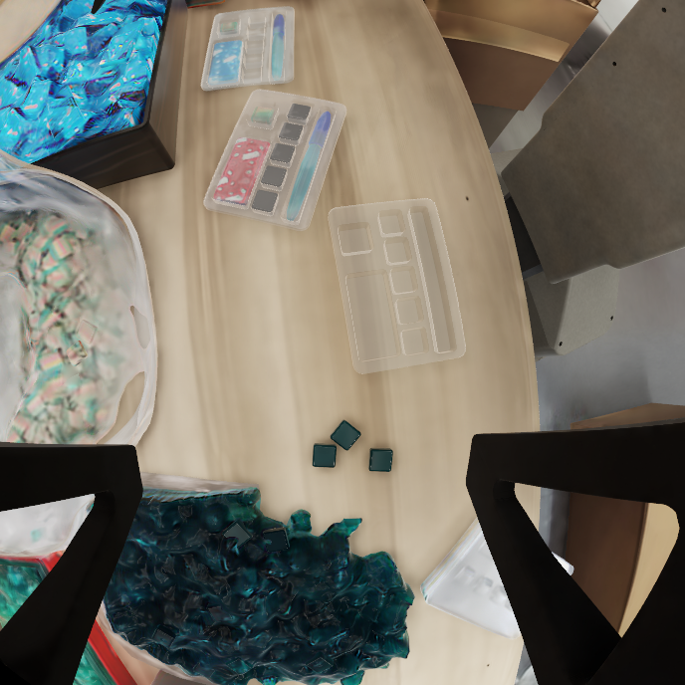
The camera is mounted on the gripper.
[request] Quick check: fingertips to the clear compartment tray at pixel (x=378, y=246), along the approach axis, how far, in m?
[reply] 0.248 m
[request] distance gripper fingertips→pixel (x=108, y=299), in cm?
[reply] 32.0 cm
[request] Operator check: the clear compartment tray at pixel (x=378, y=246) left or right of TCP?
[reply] right
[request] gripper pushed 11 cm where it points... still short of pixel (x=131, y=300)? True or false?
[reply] true
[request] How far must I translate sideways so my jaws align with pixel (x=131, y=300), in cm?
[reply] 17.0 cm to the left
